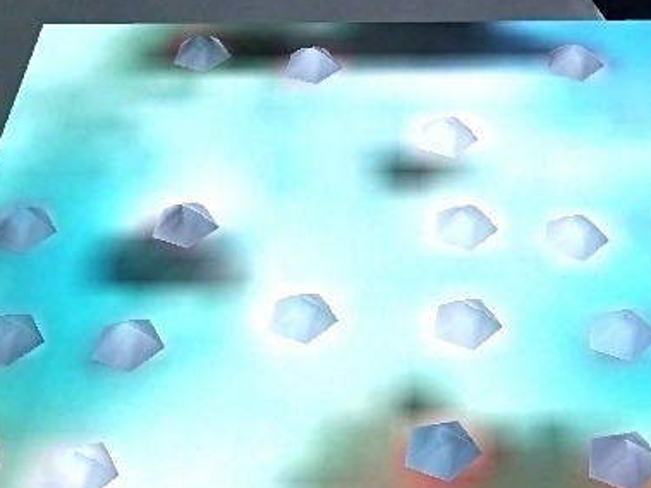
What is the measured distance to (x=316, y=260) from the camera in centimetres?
8.3

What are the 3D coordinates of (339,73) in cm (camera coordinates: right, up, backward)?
(0.1, 1.1, -9.7)

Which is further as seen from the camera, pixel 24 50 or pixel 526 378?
pixel 24 50

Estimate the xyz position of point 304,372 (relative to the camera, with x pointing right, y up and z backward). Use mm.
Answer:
(-1, -6, -77)

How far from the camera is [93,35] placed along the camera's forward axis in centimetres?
10.2

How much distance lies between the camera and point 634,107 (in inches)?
3.64

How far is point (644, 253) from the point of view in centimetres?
8.2

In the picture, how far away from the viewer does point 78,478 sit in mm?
72

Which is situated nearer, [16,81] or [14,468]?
[14,468]

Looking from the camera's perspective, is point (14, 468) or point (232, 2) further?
point (232, 2)

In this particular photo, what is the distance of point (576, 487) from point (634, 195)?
0.071ft

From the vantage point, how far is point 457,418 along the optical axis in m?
0.074

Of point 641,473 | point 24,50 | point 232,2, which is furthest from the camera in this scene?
point 24,50

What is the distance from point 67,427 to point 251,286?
1.3 centimetres

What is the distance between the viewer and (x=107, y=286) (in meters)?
0.083

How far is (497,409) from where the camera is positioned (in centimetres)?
7.4

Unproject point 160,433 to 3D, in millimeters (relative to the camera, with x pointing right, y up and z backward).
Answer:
(-8, -9, -75)

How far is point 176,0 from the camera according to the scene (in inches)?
8.61

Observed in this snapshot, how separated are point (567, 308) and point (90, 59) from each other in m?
0.037

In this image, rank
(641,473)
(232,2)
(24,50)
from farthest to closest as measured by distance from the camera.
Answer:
(24,50), (232,2), (641,473)
